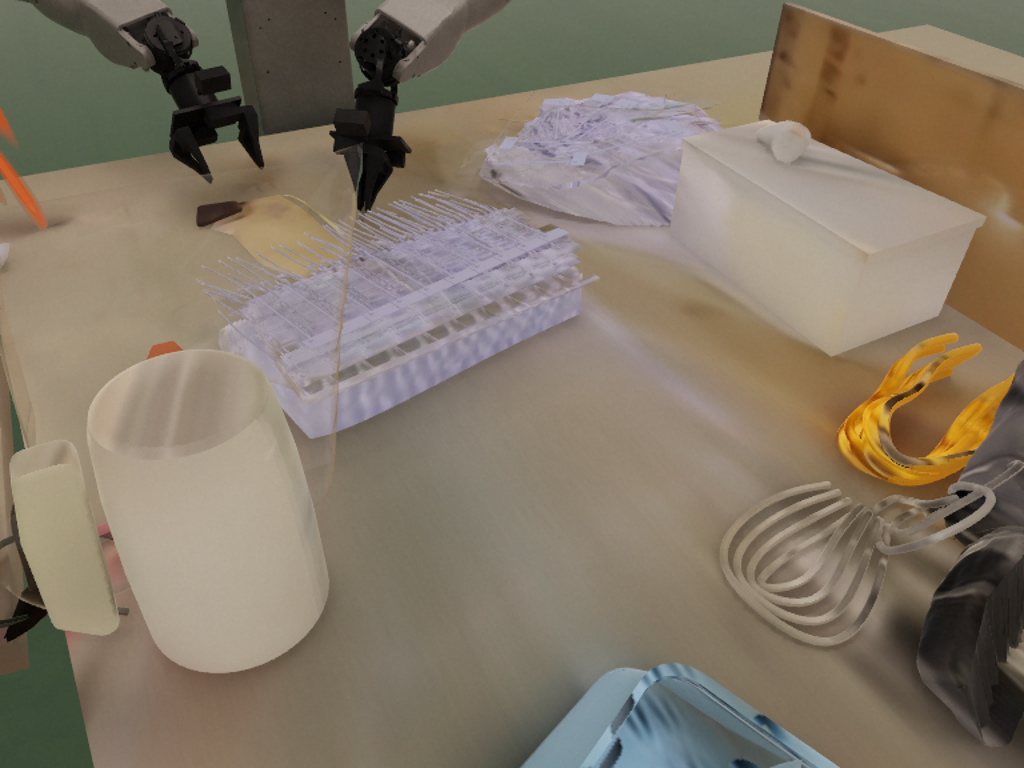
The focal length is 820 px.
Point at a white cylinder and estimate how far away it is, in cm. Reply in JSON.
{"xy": [226, 359], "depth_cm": 54.5}
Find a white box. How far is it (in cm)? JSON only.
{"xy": [886, 299], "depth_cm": 98.1}
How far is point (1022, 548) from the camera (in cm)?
66.1
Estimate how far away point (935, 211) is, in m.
0.983
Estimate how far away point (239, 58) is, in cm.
155.5
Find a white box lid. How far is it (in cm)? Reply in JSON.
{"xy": [830, 203], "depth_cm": 99.2}
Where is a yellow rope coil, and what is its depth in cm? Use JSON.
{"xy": [980, 412], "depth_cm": 88.5}
